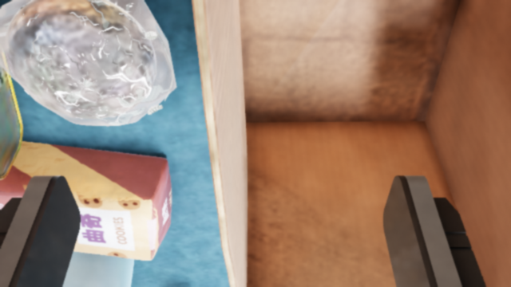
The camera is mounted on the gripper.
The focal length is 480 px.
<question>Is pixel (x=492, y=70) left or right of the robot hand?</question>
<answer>Right.</answer>
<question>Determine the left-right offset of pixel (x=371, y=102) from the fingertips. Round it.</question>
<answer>9 cm right.</answer>
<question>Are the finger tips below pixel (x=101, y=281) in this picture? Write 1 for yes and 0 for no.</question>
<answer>0.</answer>
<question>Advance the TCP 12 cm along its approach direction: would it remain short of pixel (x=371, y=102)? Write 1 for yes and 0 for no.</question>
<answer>1</answer>
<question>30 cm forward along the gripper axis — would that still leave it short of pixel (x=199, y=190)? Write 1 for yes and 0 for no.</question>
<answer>0</answer>
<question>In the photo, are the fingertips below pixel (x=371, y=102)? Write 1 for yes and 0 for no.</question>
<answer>1.</answer>
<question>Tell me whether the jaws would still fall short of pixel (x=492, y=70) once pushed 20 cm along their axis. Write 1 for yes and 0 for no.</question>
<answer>0</answer>
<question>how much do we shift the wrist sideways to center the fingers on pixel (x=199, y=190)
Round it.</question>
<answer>4 cm left.</answer>
